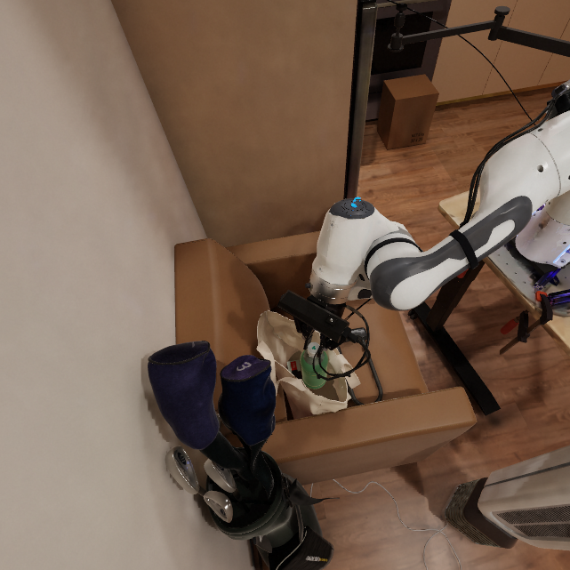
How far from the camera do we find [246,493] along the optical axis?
79.6cm

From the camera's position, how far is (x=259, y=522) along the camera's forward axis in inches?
26.76

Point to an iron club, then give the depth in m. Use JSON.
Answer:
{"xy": [181, 461], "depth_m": 0.672}

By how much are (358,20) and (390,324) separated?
100.2 cm

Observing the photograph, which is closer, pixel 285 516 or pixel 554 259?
pixel 285 516

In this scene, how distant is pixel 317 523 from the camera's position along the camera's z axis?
1.11m

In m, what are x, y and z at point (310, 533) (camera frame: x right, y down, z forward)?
(0.081, 0.768, 0.977)

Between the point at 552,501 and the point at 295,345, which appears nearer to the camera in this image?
the point at 552,501

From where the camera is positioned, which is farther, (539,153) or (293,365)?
(293,365)

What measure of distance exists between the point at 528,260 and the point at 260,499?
103.4 cm

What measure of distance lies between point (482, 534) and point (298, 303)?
3.647 feet

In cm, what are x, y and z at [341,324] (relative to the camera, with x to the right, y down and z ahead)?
(10.3, 7.2, 60.4)

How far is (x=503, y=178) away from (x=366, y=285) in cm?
27.1

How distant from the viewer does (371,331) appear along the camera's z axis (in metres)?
1.26

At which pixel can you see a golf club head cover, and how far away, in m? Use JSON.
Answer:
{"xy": [258, 395], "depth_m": 0.591}

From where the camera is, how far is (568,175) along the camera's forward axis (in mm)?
495

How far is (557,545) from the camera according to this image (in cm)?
77.8

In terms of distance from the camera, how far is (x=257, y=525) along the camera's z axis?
2.237ft

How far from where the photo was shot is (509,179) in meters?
0.51
